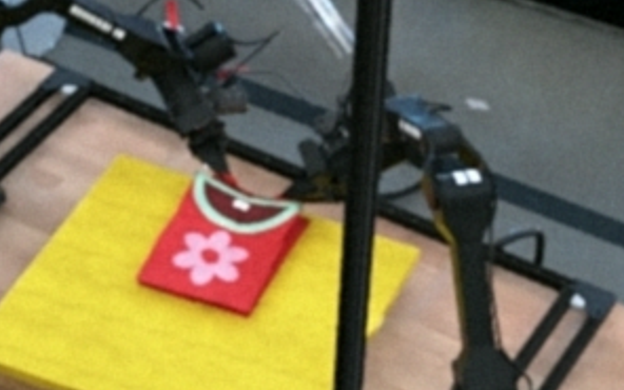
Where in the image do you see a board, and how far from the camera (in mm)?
(106, 355), 2924 mm

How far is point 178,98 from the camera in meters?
3.15

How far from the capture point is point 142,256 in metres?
3.07

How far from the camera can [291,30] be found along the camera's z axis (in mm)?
4866

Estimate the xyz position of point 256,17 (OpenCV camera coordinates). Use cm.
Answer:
(-12.6, -40.2, 489.6)

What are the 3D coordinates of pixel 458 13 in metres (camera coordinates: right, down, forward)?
(0.337, -0.417, 4.939)

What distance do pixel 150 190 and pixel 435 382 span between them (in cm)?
51.6

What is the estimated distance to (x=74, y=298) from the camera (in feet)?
9.86

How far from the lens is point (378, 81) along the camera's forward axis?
6.859ft

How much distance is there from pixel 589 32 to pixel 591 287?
1.85 metres

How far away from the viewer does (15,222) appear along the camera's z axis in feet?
10.63

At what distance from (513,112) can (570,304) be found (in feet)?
5.17

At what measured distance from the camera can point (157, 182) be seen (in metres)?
3.19

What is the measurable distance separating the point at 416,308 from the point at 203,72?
46.6 cm

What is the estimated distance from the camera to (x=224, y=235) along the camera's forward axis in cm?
307.5
